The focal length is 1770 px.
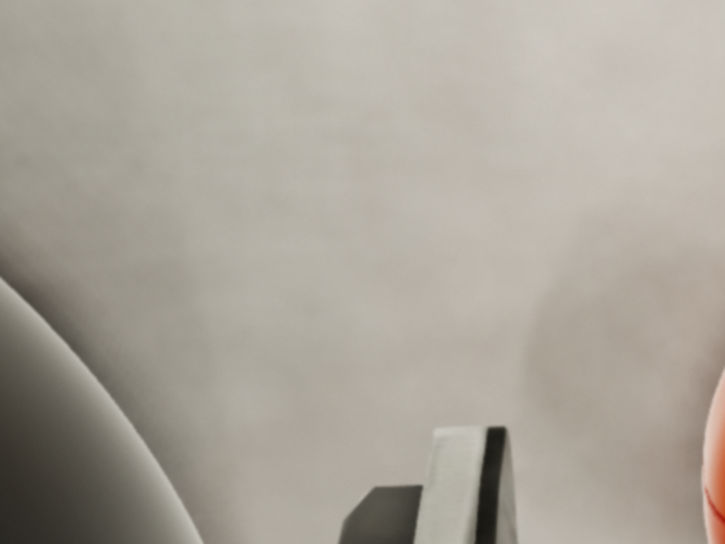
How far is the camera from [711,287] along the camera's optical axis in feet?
0.73

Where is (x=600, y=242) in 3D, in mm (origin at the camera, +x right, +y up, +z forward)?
(30, 4, 223)

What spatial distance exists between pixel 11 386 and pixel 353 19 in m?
0.06

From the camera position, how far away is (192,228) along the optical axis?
0.754 feet

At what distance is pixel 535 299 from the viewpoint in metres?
0.23

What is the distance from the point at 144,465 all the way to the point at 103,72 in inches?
1.93

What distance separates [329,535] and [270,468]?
0.01 meters

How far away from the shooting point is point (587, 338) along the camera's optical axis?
228 mm

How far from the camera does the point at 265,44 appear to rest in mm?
219

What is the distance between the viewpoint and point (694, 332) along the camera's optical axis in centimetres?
22.6

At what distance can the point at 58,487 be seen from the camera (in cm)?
19.6

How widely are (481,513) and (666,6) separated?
9.4cm

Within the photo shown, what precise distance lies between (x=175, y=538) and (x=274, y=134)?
5.2 centimetres

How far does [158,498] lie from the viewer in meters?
0.22

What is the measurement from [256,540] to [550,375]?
0.05m

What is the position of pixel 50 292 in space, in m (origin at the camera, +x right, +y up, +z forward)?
(-0.041, -0.003, 0.236)

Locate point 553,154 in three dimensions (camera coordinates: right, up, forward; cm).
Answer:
(2.4, 1.5, 22.0)

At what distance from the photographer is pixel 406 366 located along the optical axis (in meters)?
0.23
